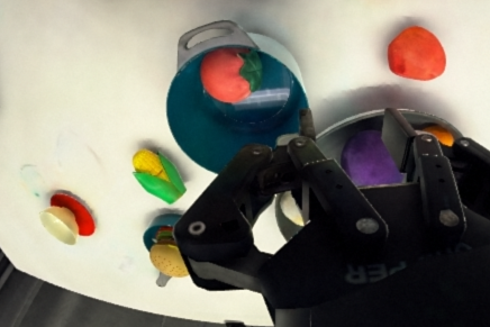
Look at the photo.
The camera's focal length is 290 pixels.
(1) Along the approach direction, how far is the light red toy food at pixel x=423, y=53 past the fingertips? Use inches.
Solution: ~3.0in
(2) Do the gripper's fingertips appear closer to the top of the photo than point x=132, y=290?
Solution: yes
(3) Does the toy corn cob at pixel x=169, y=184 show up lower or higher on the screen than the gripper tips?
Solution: lower
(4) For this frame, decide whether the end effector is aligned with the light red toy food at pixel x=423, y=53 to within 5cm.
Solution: no
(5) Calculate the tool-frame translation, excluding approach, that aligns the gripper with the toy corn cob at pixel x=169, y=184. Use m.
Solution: 0.172m left, then 0.126m down
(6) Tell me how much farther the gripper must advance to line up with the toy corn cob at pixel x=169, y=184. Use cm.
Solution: ~9.3cm
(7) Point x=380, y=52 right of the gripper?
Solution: yes
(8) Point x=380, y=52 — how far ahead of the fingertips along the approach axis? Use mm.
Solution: ~125mm
